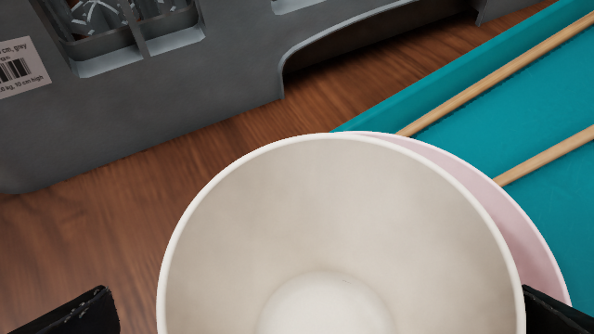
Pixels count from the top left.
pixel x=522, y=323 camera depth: 7.6cm
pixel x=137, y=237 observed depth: 19.0cm
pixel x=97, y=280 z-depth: 17.8cm
